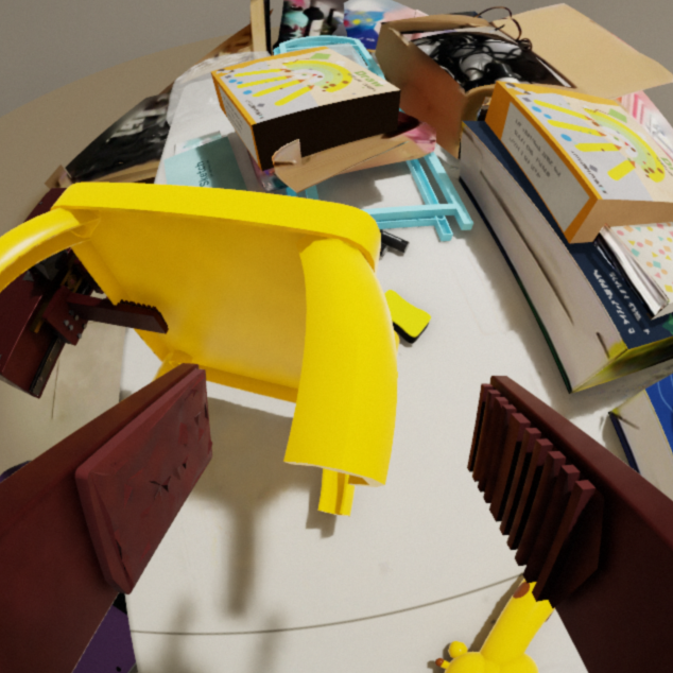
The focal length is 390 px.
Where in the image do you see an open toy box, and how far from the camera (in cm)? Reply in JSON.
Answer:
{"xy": [303, 97], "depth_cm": 37.4}

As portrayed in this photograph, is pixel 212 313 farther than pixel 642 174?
No

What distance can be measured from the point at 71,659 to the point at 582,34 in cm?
78.1

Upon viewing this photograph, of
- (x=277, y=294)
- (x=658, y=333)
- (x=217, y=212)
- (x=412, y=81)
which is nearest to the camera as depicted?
(x=217, y=212)

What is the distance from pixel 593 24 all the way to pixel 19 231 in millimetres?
776

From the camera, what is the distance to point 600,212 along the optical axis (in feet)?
0.88

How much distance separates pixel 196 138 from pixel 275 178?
228mm

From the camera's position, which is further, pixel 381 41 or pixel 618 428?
pixel 381 41

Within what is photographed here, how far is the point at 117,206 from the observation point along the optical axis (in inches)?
5.21

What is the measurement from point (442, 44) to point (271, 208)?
650 mm

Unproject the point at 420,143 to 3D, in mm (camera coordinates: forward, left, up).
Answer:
(449, -107, 247)

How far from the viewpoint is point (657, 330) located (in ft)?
0.86

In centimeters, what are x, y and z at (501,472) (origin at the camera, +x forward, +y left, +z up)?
(6.1, -2.9, -2.4)

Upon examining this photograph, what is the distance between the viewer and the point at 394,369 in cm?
9.6

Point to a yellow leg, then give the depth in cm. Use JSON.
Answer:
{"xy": [7, 262], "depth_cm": 11.6}

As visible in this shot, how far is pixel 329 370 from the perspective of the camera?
0.285ft

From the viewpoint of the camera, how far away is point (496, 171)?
1.214 ft

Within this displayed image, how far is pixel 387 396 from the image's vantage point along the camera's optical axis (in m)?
0.09

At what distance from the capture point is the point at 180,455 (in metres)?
0.06
